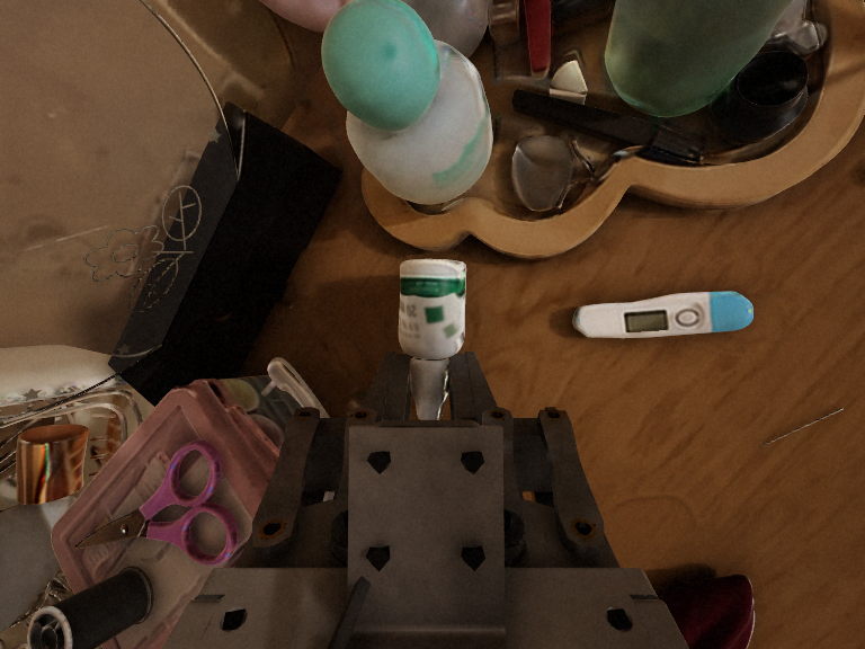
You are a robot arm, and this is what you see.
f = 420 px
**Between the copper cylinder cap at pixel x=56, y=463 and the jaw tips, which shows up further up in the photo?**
the jaw tips

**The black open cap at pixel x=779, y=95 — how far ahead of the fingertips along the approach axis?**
0.023 m

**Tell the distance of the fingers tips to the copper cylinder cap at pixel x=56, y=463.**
0.222 m

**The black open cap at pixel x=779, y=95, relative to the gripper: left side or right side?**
right

